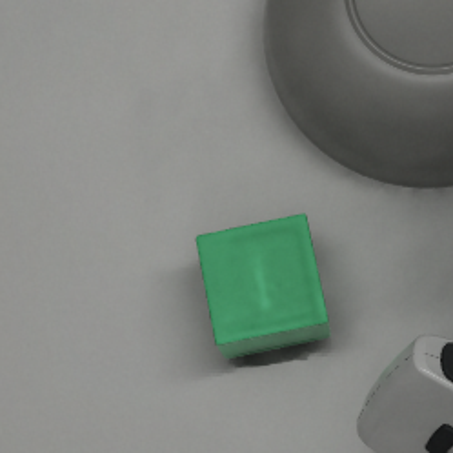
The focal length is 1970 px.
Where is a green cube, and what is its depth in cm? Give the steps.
Location: (242, 264)
Endpoints: (207, 298), (319, 274)
Apparent size = √((319 - 207)² + (298 - 274)²) = 115 px
Physical size ≈ 5.5 cm
Distance from the camera = focal length × physical size / apparent size = 1970 × 5.5 / 115 = 94.2 cm
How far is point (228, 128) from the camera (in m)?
1.014
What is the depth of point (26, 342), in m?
0.989
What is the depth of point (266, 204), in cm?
100.6
